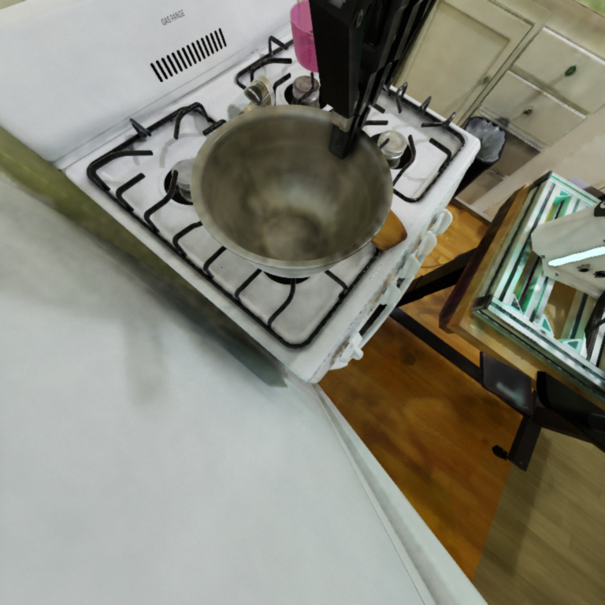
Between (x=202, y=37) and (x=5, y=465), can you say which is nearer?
(x=5, y=465)

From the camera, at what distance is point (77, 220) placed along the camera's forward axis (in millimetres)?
393

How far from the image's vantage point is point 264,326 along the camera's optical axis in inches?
9.72

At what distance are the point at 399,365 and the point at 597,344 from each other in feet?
2.81

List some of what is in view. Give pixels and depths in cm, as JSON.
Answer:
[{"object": "burner grate", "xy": [402, 87], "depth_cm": 35.4}, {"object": "steel mixing bowl", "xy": [280, 208], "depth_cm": 25.0}, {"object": "drawer", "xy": [551, 115], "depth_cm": 93.9}]

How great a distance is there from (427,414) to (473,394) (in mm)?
361

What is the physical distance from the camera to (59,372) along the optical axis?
77 millimetres

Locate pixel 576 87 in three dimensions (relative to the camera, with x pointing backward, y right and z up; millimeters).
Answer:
(-846, 1309, 1030)

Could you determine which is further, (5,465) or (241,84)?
(241,84)

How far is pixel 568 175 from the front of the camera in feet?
3.48

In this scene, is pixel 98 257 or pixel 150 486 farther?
pixel 98 257

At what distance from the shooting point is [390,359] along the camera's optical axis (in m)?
1.18

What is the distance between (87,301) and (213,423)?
13.6 cm

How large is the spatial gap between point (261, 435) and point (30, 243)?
0.26 meters

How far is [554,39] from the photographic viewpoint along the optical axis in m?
0.80

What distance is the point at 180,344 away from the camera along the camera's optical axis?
0.615 feet

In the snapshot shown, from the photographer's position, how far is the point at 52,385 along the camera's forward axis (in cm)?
7.0

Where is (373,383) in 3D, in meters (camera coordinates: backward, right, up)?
(-1.133, 0.456, -0.517)
